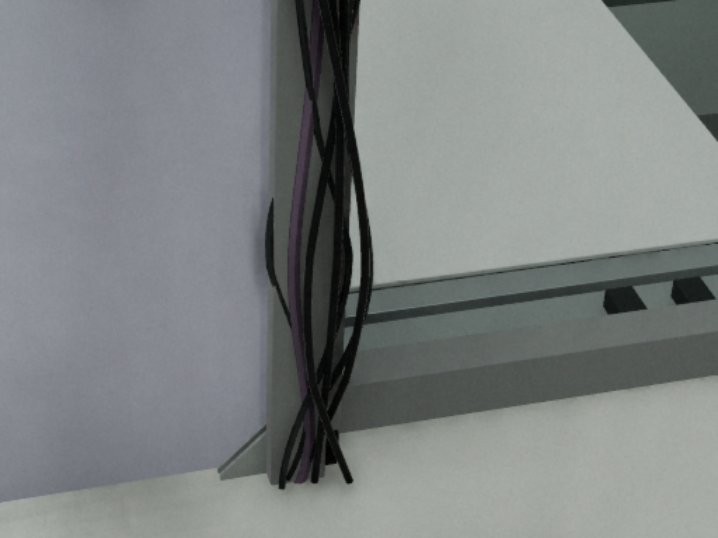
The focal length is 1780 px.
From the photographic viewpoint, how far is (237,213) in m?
0.754

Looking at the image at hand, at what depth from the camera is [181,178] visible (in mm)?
736

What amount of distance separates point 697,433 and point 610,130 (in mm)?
289

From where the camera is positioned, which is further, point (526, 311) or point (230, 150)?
point (526, 311)

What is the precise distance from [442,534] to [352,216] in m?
0.264

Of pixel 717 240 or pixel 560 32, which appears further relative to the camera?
pixel 560 32

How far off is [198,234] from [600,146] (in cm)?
40.5

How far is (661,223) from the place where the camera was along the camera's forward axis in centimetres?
102.6

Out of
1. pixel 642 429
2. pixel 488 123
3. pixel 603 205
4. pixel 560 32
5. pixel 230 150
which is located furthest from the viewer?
pixel 560 32

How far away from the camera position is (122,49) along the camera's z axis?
2.275 feet

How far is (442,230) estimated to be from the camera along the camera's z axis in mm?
1011

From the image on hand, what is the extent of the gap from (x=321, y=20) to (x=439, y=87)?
18.09 inches

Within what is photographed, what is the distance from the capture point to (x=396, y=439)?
0.858 meters

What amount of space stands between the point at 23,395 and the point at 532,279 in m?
0.320

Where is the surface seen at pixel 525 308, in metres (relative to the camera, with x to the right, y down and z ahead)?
(0.090, 0.022, 0.960)

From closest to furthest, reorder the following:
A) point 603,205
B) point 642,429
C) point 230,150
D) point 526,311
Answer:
point 230,150 → point 642,429 → point 526,311 → point 603,205

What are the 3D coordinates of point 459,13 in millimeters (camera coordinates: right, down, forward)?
(69, -176, 1226)

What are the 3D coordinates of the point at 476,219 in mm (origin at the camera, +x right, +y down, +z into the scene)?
(67, -29, 1022)

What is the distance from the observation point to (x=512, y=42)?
3.920ft

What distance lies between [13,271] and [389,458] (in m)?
0.211

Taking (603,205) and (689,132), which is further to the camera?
(689,132)

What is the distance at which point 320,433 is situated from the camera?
0.808 meters

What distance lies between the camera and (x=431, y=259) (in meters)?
0.987
